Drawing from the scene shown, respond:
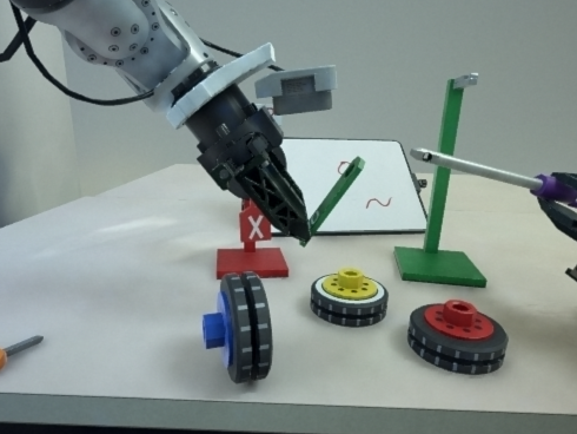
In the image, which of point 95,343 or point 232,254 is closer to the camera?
point 95,343

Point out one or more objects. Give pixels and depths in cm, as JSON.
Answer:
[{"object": "purple looped handle", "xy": [541, 184], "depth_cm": 35.6}, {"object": "green tag", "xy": [319, 218], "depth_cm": 30.4}, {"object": "red hub", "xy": [448, 323], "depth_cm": 29.0}, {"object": "tyre", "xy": [456, 352], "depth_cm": 26.5}, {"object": "yellow hub", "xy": [340, 287], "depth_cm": 34.8}, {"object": "green stand", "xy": [426, 268], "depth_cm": 44.2}]

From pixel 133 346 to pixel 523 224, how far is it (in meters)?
0.689

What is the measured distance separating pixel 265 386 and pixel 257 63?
0.215 meters

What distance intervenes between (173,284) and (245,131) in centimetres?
20.5

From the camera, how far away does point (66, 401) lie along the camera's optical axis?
24.0cm

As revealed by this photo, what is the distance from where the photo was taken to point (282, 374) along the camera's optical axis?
26.4 centimetres

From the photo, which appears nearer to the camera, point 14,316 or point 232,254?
point 14,316

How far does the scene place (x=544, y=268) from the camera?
48.5cm

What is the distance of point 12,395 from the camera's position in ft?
0.788

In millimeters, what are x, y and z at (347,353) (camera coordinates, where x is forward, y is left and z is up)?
(291, -46, -106)

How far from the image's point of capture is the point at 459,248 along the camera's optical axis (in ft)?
1.812

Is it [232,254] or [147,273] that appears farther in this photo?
[232,254]

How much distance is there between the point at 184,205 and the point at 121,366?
0.506m

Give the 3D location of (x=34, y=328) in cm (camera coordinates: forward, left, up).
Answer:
(31.1, 20.8, -9.1)

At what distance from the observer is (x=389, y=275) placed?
44.5cm

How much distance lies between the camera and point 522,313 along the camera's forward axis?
1.196 feet

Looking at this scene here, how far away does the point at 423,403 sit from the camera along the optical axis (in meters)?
0.240
